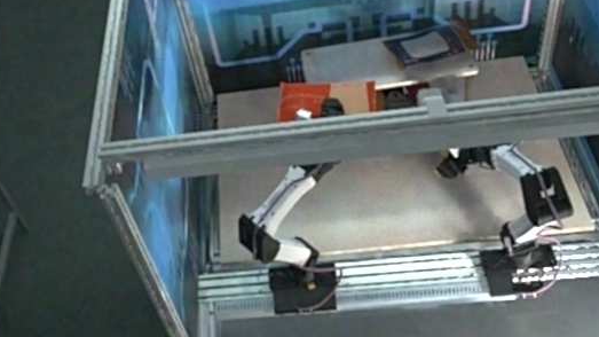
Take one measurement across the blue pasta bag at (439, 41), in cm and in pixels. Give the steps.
True size: about 24.0 cm
Edge pixels: (395, 57), (469, 31)
Size in pixels = sqrt((469 - 395)^2 + (57 - 31)^2) = 78 px
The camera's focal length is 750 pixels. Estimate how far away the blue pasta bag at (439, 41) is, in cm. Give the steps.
Distance = focal length * true size / size in pixels = 750 * 24.0 / 78 = 230.8 cm
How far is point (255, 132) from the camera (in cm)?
138.1
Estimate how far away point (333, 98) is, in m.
2.051
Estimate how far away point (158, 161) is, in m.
1.407
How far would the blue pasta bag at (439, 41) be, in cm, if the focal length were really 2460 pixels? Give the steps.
Distance = focal length * true size / size in pixels = 2460 * 24.0 / 78 = 756.9 cm
